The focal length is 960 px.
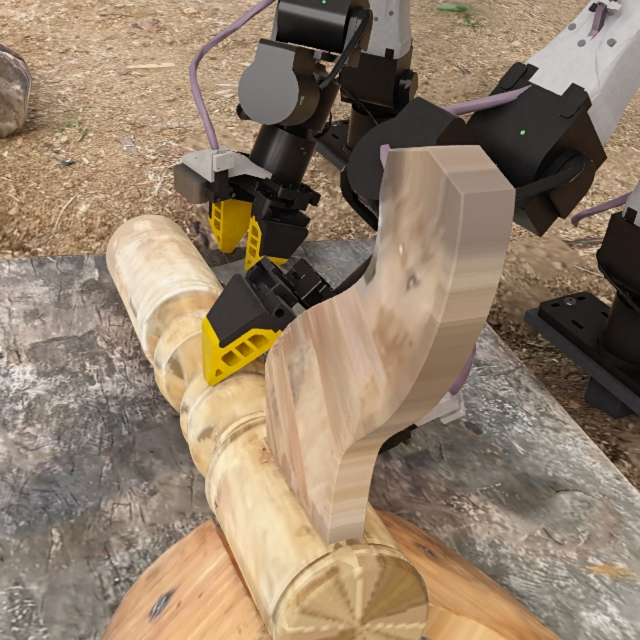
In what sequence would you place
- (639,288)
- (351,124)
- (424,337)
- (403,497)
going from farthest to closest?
(351,124), (639,288), (403,497), (424,337)

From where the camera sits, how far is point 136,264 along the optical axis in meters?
0.797

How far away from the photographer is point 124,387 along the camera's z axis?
0.794 metres

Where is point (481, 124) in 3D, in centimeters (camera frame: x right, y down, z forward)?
(10.5, -12.7, 62.4)

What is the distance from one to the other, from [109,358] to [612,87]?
0.464m

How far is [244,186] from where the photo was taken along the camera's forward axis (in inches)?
36.28

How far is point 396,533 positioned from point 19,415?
0.340 m

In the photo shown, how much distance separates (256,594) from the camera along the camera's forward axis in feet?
1.588

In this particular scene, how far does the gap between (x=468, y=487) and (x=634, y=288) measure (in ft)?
0.767

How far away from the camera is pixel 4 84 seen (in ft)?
4.076

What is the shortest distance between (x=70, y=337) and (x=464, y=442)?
0.354 metres

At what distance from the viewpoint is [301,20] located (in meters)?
0.881

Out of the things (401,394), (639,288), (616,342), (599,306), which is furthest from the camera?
(599,306)

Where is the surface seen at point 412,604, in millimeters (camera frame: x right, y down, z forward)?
(45, 140, 469)

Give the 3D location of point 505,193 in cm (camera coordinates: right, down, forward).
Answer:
(5.8, -4.0, 30.1)

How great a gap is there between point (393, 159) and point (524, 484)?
0.464 metres

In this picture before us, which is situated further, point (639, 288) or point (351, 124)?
point (351, 124)

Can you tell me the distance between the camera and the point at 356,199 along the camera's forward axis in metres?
0.591

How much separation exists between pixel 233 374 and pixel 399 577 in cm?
20.4

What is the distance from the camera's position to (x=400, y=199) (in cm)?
33.8

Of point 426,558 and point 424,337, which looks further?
point 426,558

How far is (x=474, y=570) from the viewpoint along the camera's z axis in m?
0.586

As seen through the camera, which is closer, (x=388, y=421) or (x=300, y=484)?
(x=388, y=421)
